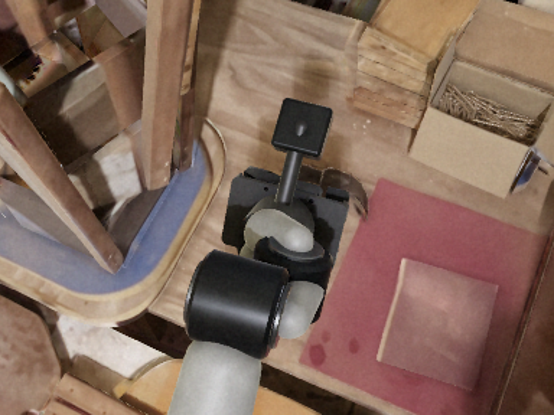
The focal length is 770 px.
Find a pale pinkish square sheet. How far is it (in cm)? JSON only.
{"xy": [416, 327], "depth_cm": 92.0}
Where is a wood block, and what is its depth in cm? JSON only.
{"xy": [374, 105], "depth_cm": 104.6}
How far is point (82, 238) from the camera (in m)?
0.835
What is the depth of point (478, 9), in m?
0.993
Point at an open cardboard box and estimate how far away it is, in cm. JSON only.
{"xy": [491, 170], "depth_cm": 94.1}
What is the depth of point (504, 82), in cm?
96.0
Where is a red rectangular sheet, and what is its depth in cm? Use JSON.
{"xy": [511, 261], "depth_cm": 94.5}
